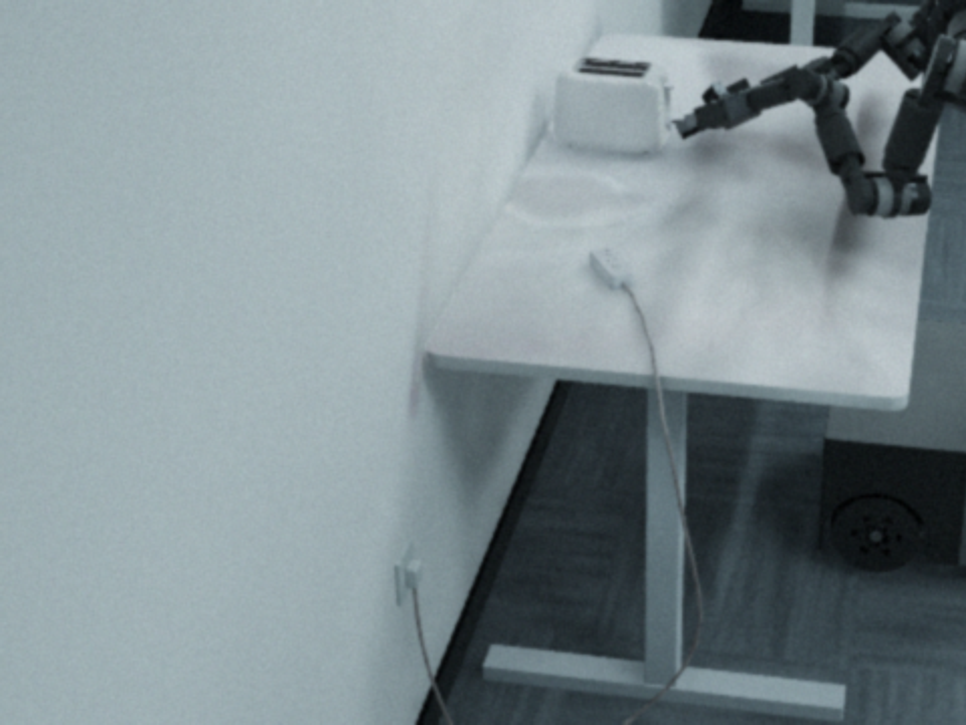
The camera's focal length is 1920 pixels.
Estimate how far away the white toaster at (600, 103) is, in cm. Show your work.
True size ~ 23.9 cm
Opposite edges: (553, 99), (669, 110)
Size in the image = sqrt((669 - 553)**2 + (110 - 99)**2) = 117 px
Depth = focal length * true size / size in the image = 1920 * 23.9 / 117 = 392.2 cm
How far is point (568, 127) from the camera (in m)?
3.955
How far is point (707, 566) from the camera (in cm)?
396.8
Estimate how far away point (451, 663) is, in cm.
359.5
